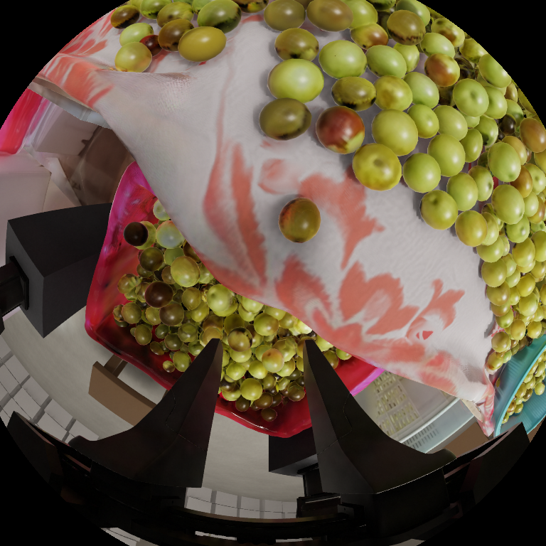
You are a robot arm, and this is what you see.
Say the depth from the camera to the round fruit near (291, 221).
0.118 m.
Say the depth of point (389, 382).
0.577 m.
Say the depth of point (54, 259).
0.183 m.
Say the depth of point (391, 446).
0.040 m.
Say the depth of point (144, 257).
0.207 m.
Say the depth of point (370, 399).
0.588 m.
